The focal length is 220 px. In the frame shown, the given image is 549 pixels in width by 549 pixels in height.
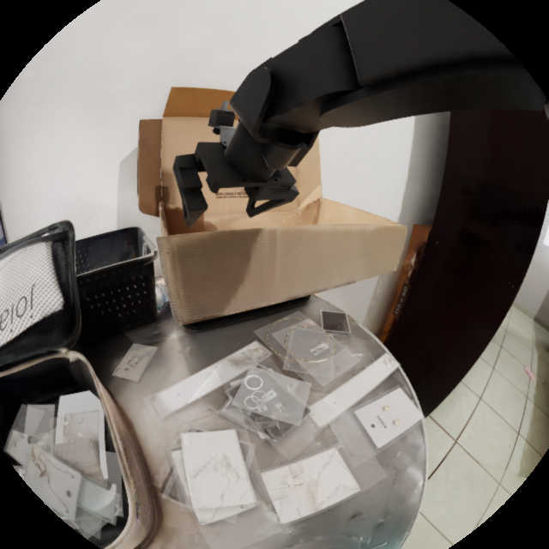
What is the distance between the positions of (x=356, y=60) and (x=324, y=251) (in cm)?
17.2

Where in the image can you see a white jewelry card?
(218,449)

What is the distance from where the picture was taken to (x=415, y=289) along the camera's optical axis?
2.929ft

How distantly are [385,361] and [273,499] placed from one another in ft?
0.797

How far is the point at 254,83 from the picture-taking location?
0.128 meters

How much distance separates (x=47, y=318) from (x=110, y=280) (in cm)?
10.6

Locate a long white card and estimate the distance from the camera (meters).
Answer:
(165, 397), 0.211 meters

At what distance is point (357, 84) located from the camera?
91 mm

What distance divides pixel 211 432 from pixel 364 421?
0.168 metres

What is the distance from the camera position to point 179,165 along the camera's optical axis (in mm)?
190

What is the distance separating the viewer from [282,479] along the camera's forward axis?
14.7 cm

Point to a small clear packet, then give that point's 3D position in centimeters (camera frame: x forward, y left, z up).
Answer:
(136, 368), at (23.8, 18.1, -12.3)

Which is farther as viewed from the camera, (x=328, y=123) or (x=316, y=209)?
(x=316, y=209)

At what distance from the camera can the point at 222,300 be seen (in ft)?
0.607

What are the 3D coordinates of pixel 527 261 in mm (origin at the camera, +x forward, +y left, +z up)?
(409, -875, 46)

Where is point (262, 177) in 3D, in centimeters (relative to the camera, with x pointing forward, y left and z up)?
(20.7, 1.2, 9.5)

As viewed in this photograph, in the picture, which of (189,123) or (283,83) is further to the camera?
(189,123)

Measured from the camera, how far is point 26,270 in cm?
15.0

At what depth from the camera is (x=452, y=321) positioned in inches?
28.62

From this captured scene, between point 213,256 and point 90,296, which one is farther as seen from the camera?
point 90,296
